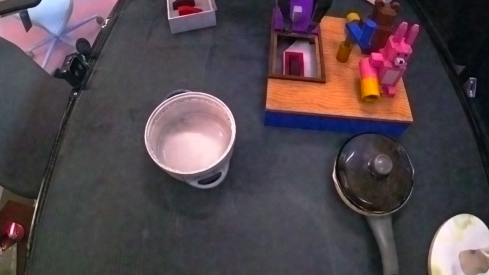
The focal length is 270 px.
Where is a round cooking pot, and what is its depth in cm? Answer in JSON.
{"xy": [199, 135], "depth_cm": 38.7}
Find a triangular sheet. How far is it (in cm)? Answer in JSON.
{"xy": [5, 270], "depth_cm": 40.8}
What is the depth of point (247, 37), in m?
0.509
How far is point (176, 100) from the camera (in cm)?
36.2
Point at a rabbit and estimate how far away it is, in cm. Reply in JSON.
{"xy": [385, 74], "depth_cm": 35.2}
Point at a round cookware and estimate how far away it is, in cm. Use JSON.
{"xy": [382, 166], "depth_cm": 29.9}
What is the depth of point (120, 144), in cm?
38.0
